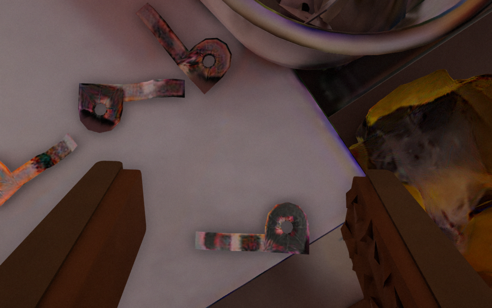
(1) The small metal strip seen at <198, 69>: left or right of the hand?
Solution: Left.
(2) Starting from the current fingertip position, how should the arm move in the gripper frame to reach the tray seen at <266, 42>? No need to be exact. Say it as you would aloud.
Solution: Zero centimetres to the right, two centimetres up and two centimetres forward.
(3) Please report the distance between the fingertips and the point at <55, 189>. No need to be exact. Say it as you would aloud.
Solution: Five centimetres.
